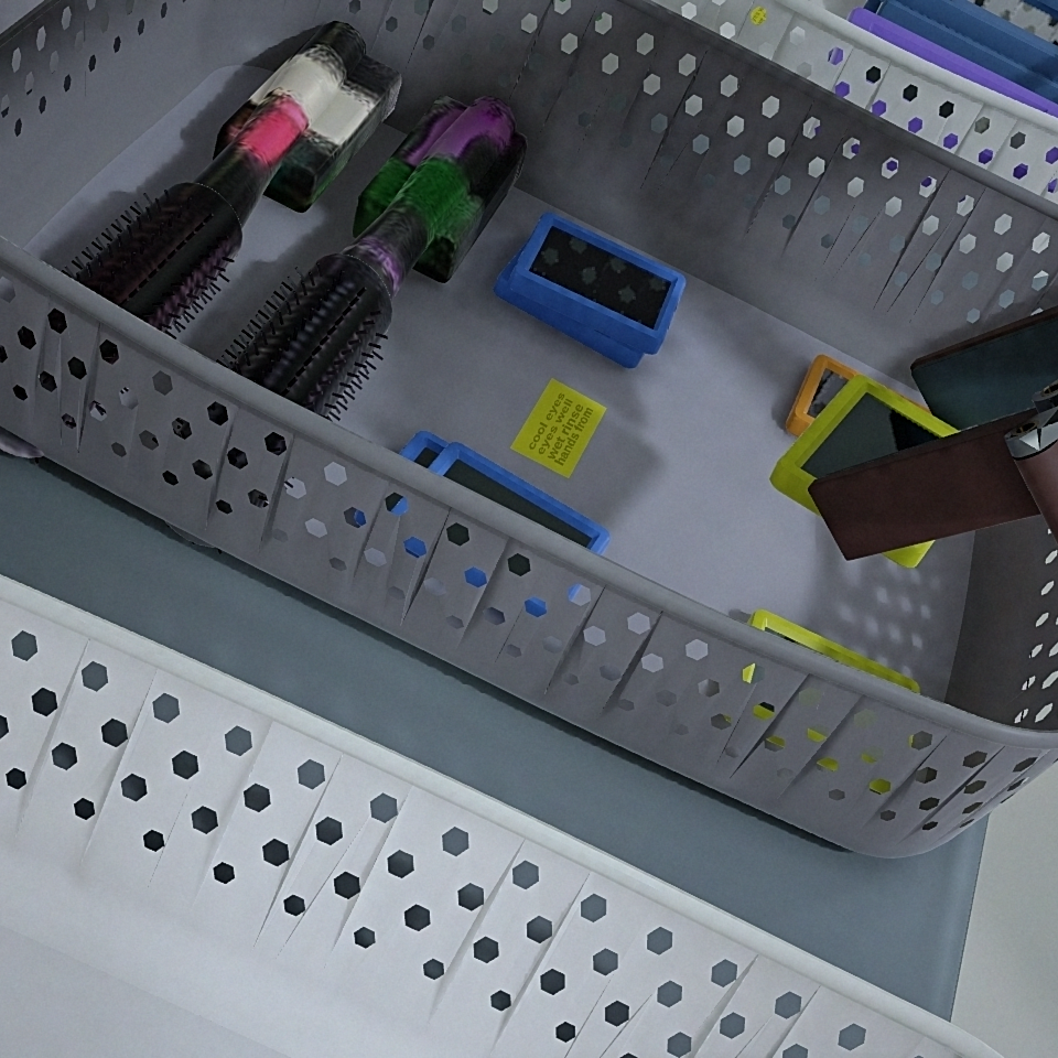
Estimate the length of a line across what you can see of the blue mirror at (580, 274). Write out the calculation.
Actual size ≈ 5.2 cm
Edges: (524, 248), (672, 317)
Size in pixels = √((672 − 524)² + (317 − 248)²) = 163 px
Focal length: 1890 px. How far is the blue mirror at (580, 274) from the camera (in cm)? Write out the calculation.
Distance from the camera = focal length × actual size ÷ size in pixels = 1890 × 5.2 ÷ 163 = 60.3 cm
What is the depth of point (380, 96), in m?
0.630
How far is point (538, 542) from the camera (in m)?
0.423
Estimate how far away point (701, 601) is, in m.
0.538
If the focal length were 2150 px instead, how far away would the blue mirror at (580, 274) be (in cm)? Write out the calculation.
Distance from the camera = focal length × actual size ÷ size in pixels = 2150 × 5.2 ÷ 163 = 68.6 cm
